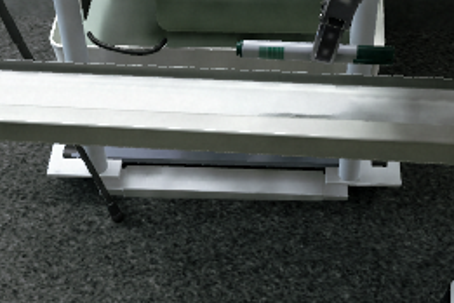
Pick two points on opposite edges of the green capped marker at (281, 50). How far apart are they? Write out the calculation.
Real size ~ 6.8 cm
Endpoints: (236, 48), (311, 52)
Size in pixels = sqrt((311 - 236)**2 + (52 - 48)**2) = 75 px
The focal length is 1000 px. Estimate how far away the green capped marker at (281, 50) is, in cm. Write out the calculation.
Distance = focal length * real size / size in pixels = 1000 * 6.8 / 75 = 90.7 cm
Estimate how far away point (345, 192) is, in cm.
173.4
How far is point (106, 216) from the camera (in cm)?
174.1
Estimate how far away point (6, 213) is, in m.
1.758
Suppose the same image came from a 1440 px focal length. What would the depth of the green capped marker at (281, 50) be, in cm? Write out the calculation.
Distance = focal length * real size / size in pixels = 1440 * 6.8 / 75 = 130.6 cm
